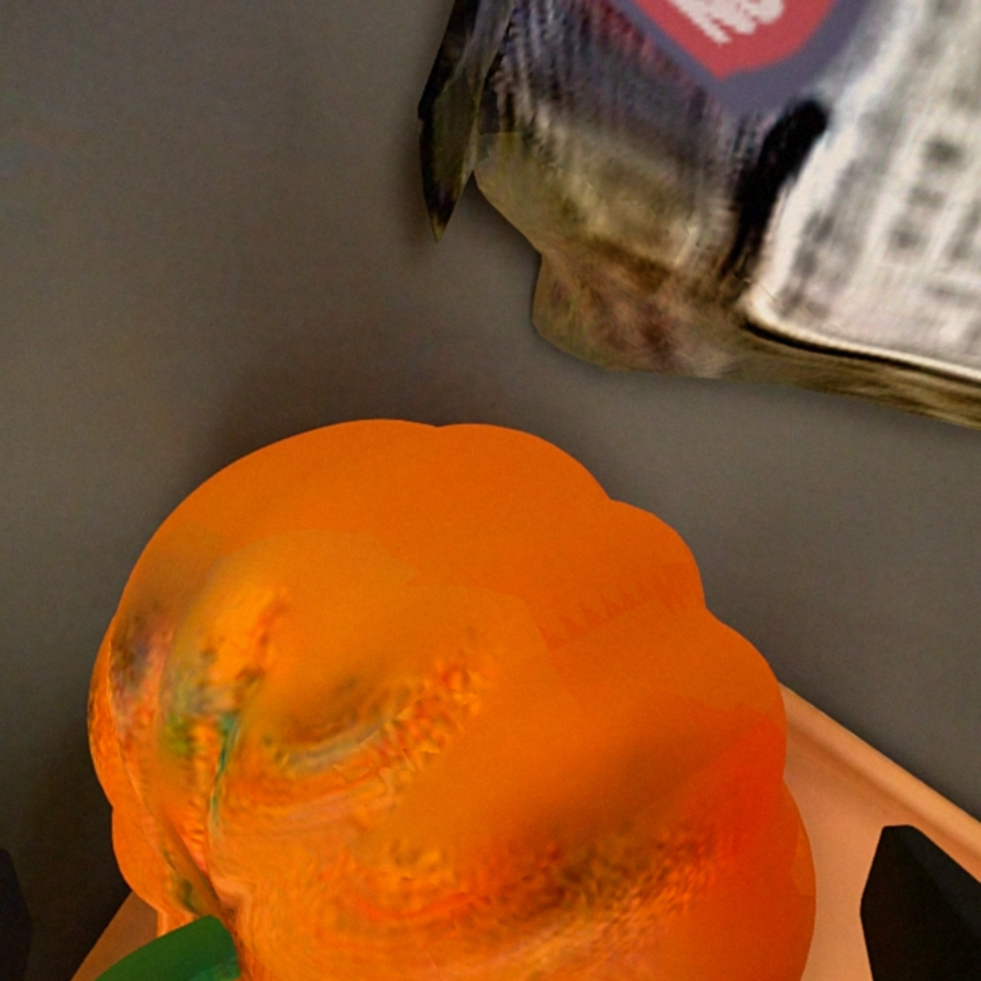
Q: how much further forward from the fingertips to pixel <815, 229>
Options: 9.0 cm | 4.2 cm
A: 4.2 cm
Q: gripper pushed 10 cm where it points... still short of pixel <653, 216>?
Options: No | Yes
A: No
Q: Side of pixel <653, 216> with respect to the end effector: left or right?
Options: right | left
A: right
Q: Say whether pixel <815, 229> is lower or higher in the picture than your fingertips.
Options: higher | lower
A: higher
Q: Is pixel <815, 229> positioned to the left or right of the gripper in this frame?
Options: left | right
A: right
